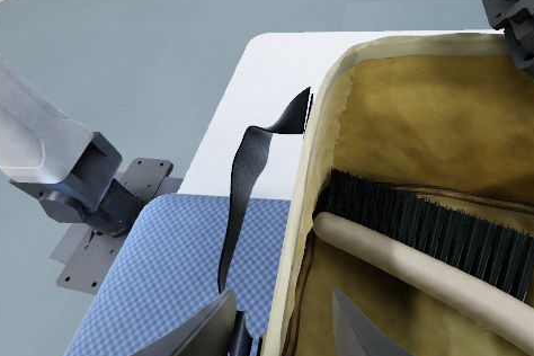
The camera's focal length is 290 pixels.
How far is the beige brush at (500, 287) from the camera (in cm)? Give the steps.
True size ~ 6.0 cm
Endpoints: (479, 322), (532, 236)
Apparent size = sqrt((532 - 479)**2 + (322 - 236)**2) = 101 px
Depth = focal length * true size / apparent size = 290 * 6.0 / 101 = 17.2 cm
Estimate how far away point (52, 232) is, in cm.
119.2
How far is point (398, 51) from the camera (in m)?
0.17
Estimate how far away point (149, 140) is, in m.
1.45
